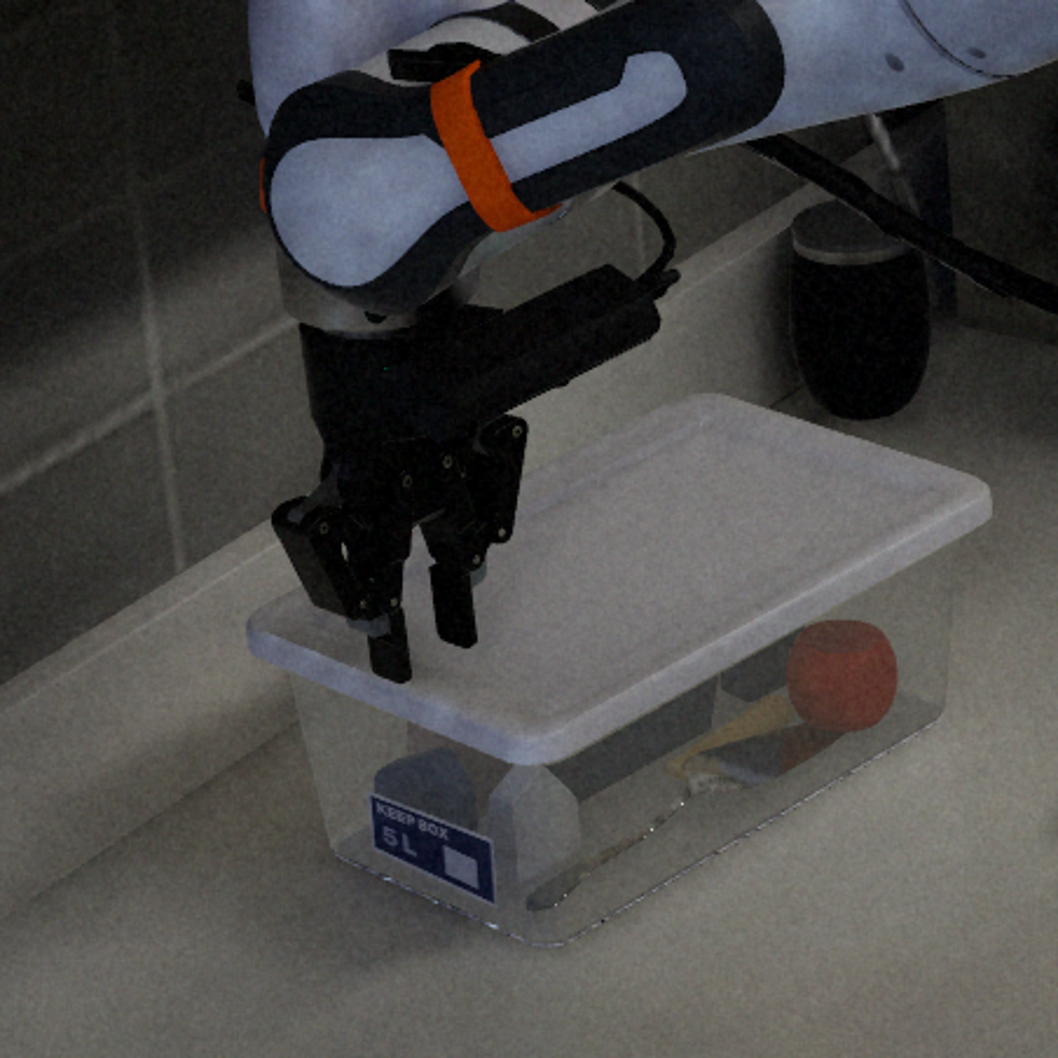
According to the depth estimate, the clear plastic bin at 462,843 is 2.06 meters from the camera.
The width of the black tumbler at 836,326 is 0.08 meters.
